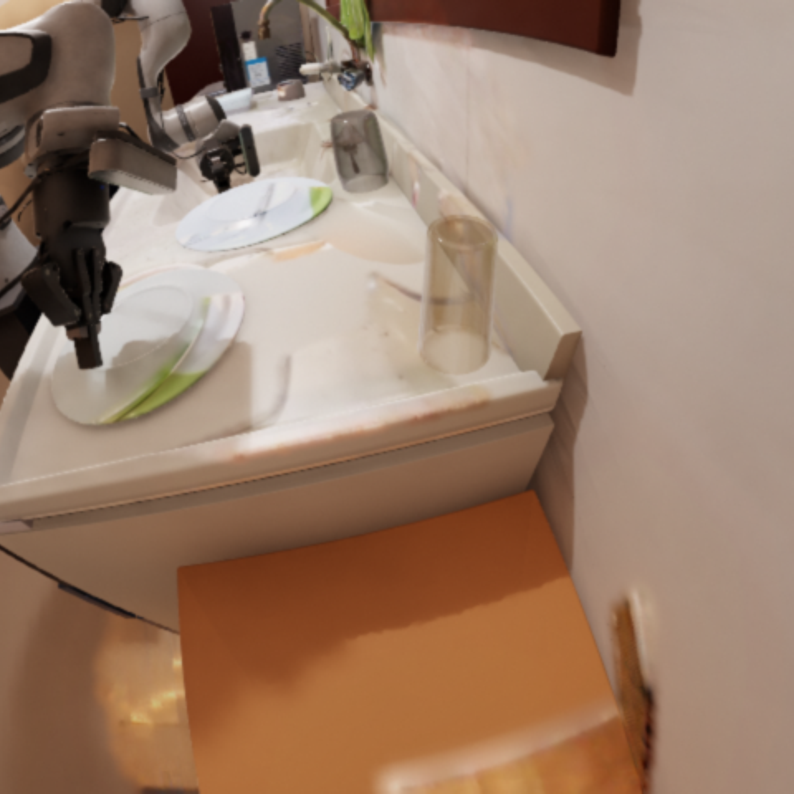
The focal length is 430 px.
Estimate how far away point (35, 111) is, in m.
0.227
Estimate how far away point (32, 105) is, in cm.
22.4
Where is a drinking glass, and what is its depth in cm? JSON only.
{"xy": [455, 260], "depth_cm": 27.6}
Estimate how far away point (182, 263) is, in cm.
52.2
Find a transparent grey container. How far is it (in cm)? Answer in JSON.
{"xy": [359, 154], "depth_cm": 55.1}
